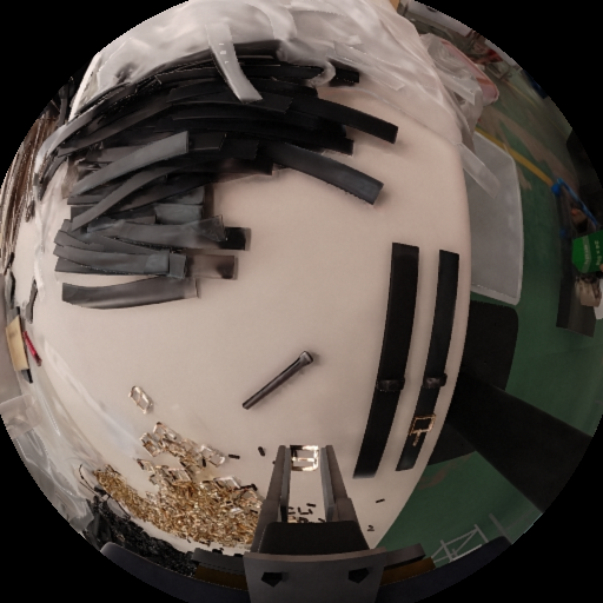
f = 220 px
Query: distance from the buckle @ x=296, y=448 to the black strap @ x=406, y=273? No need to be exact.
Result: As the crow flies, the buckle @ x=296, y=448 to the black strap @ x=406, y=273 is 14 cm.
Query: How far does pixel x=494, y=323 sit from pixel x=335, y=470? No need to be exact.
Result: A string stretched from pixel x=335, y=470 to pixel x=494, y=323 would measure 72 cm.
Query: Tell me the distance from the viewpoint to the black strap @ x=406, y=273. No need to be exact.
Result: The camera is separated from the black strap @ x=406, y=273 by 14 cm.
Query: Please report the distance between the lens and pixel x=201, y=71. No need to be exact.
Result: Relative to the camera, pixel x=201, y=71 sits at a depth of 9 cm.
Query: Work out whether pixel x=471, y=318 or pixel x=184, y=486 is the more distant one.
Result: Between pixel x=184, y=486 and pixel x=471, y=318, the one that lies farther from the camera is pixel x=471, y=318.
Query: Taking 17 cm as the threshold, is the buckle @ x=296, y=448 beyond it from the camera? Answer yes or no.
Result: no
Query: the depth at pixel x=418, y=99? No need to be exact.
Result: In this image, the depth of pixel x=418, y=99 is roughly 12 cm.
